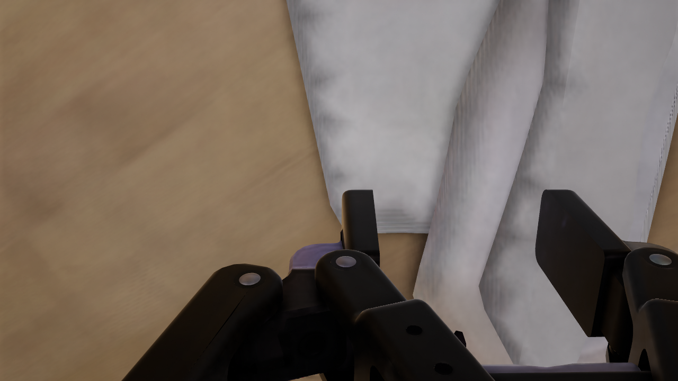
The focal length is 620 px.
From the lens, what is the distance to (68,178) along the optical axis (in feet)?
0.664

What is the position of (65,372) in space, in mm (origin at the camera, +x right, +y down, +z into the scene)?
(-104, 70, 235)

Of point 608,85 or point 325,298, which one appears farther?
point 608,85

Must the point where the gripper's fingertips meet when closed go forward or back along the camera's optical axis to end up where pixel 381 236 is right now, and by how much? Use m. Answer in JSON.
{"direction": "forward", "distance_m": 0.045}

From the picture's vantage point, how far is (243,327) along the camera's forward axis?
0.342 feet

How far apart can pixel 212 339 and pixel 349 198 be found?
0.066 meters

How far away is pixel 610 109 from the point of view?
184 millimetres

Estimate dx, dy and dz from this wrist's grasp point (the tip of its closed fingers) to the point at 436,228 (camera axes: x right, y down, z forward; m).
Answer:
(0.001, 0.005, 0.036)

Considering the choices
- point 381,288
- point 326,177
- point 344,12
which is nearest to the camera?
point 381,288

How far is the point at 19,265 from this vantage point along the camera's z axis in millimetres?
216

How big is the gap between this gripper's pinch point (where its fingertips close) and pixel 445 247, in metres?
0.040

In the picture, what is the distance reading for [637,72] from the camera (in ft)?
0.593

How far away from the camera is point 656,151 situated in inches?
7.54

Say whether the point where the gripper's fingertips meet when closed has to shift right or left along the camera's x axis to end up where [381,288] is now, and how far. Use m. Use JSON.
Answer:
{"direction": "left", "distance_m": 0.024}

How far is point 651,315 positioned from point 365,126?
0.111 meters

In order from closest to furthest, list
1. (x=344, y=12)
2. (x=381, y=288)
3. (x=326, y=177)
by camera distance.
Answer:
(x=381, y=288) → (x=344, y=12) → (x=326, y=177)

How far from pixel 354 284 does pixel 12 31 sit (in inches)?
5.44

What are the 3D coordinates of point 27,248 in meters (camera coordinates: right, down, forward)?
(-0.107, 0.020, 0.213)

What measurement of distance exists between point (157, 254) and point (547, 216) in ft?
0.428

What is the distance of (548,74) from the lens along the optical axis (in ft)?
0.588

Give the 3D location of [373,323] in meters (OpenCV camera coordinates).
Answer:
(0.005, 0.020, 0.094)

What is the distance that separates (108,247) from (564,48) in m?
0.161

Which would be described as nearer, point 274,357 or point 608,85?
point 274,357

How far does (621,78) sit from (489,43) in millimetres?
40

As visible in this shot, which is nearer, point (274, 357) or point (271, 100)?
point (274, 357)

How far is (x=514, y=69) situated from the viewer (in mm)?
180

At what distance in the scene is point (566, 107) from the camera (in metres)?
0.182
